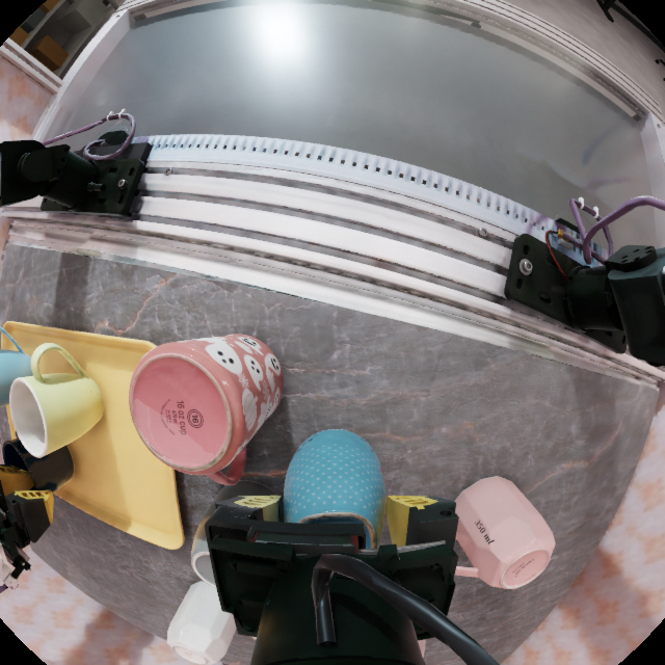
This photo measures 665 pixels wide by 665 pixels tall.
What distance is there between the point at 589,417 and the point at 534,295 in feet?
0.602

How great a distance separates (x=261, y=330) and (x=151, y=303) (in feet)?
0.423

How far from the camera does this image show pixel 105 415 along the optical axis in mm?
284

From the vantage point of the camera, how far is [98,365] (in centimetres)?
28.2

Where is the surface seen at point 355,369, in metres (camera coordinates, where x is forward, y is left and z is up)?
(0.272, -0.021, -0.033)

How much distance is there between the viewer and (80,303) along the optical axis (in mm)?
284

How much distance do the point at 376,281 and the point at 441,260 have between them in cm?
6.5

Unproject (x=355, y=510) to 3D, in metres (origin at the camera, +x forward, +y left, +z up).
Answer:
(0.144, -0.013, -0.097)

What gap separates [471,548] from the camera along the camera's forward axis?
0.682ft

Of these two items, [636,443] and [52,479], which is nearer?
[52,479]

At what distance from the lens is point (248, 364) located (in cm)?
20.1

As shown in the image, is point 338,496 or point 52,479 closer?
point 338,496

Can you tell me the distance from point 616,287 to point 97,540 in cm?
71.1

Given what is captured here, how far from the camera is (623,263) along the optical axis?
142 mm

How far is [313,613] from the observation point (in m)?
0.063

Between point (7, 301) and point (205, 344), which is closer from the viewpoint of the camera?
point (205, 344)

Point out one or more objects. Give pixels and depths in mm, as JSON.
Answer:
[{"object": "yellow-green mug", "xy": [51, 401], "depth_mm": 195}, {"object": "pink mug", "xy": [486, 537], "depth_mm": 196}]

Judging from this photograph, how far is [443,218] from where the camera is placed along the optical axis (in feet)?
0.898
